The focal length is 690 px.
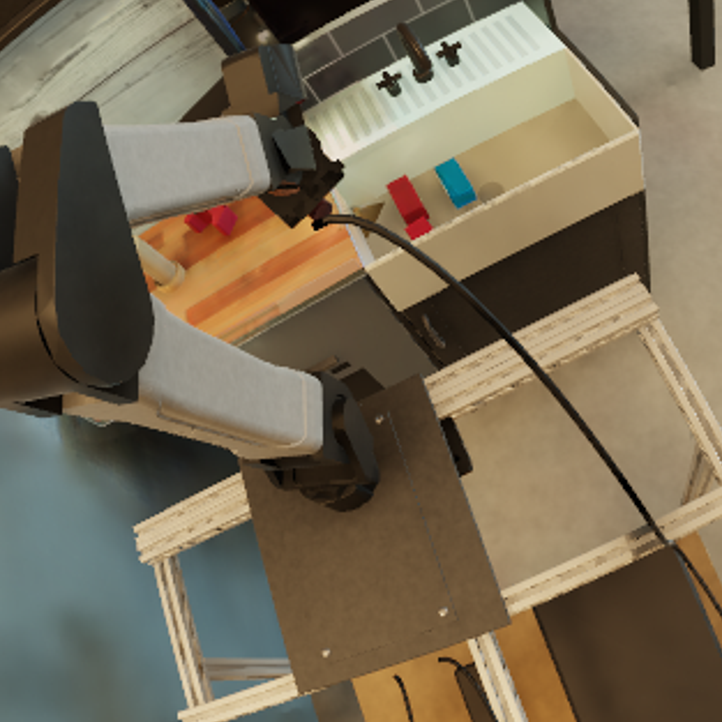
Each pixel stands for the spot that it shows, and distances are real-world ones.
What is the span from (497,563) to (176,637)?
2.056 feet

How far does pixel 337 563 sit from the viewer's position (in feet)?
1.832

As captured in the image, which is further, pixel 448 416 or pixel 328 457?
pixel 448 416

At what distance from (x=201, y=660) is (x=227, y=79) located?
1.732ft

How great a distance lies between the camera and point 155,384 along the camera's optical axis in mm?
317

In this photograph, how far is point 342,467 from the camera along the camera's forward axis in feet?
1.772

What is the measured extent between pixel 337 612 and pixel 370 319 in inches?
16.43

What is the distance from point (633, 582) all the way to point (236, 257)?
581 millimetres

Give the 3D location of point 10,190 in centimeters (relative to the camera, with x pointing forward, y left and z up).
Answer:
(30.2, 16.9, 8.6)

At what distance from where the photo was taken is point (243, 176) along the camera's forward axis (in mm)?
433

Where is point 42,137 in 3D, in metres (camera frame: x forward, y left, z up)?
(0.263, 0.133, 0.097)

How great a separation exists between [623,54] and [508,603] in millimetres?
1337

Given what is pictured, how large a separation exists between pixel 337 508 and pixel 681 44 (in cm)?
136.3

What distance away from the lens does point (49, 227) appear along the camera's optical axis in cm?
25.2

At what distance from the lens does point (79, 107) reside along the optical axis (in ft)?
0.883

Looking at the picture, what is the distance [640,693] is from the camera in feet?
1.877

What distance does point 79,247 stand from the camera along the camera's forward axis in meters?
0.262

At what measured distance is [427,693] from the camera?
89.4 centimetres

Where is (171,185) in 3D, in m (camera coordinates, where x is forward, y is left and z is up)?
(0.365, 0.103, 0.098)
